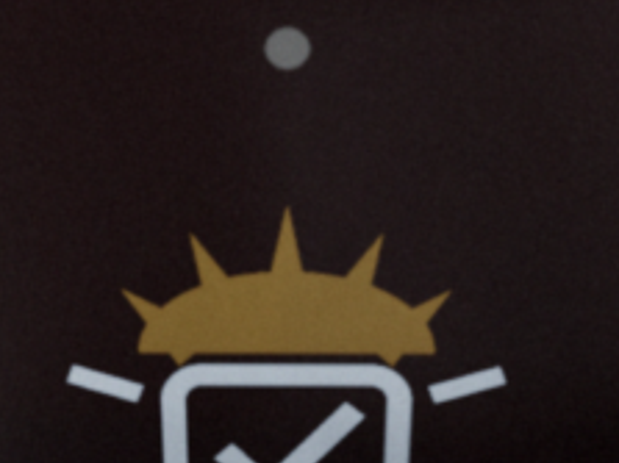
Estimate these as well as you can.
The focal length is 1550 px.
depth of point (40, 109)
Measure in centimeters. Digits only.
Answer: 10.2
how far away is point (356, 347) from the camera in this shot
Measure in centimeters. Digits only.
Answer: 11.0
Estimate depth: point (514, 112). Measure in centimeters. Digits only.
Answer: 10.3
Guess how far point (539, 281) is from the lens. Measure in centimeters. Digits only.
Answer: 10.8
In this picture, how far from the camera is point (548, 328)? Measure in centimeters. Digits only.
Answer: 11.0
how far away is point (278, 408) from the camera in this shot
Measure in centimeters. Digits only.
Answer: 11.3
